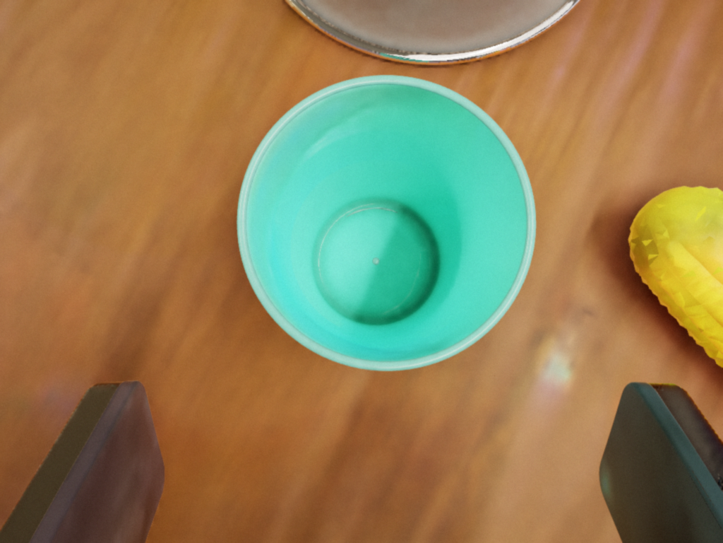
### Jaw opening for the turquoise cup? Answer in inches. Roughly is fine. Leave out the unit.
2

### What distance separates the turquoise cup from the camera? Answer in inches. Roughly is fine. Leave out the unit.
6

